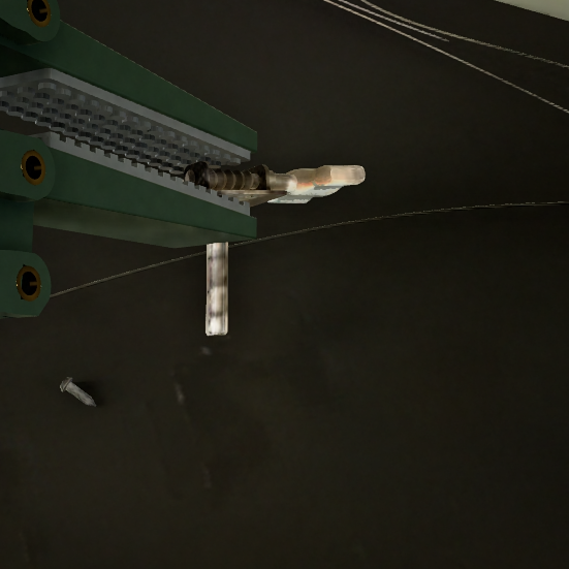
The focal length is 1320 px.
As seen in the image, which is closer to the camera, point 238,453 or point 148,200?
point 148,200

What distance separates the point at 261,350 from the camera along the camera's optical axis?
31.6 centimetres

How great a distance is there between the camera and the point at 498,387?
1.034ft

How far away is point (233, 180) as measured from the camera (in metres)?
0.295

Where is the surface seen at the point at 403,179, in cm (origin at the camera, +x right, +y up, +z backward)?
(3.1, 2.7, -34.0)

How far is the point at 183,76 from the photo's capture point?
1.151 feet

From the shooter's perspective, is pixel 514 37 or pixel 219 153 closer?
pixel 219 153

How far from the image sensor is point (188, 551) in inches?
11.51

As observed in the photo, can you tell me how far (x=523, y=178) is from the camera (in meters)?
0.343

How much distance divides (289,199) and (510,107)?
0.240 ft

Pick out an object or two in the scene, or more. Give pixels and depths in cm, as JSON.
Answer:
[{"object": "tuning peg", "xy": [281, 186], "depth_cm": 30.4}]

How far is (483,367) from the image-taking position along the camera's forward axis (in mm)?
317

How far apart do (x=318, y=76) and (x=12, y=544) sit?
14.6cm

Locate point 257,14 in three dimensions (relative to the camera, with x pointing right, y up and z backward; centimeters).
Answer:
(-0.7, 7.4, -36.2)

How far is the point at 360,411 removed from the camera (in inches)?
12.21

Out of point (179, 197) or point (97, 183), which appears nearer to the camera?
point (97, 183)

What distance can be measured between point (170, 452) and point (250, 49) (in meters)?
0.116

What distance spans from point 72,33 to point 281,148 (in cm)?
10.6
